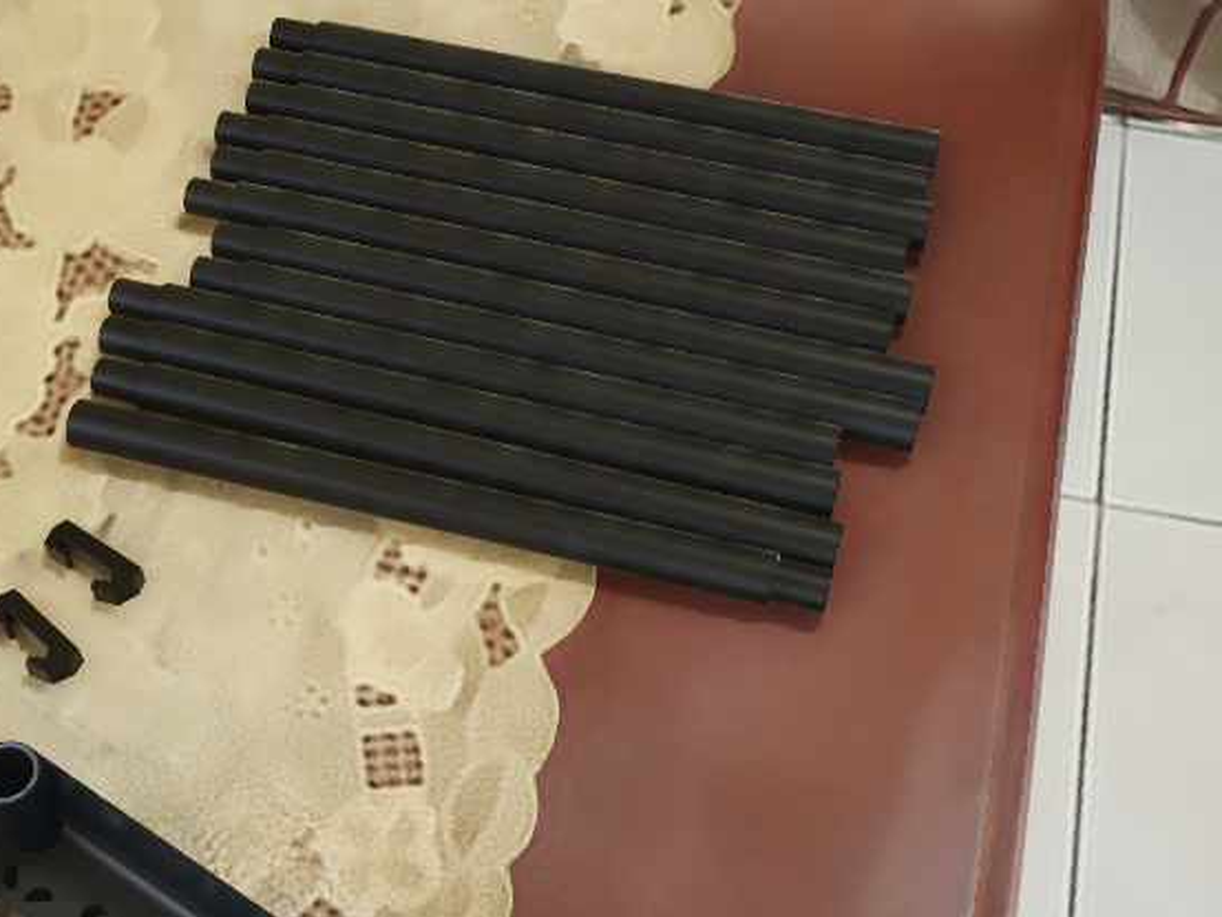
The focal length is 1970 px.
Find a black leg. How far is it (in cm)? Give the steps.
Position in the image: (396, 493)
Edge pixels: (66, 422), (828, 591)
Apparent size = sqrt((828 - 66)^2 + (591 - 422)^2) = 781 px
Physical size: about 24.7 cm
Depth = focal length * physical size / apparent size = 1970 * 24.7 / 781 = 62.3 cm
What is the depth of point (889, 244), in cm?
66.3
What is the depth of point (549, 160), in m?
0.69
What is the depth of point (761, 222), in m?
0.67
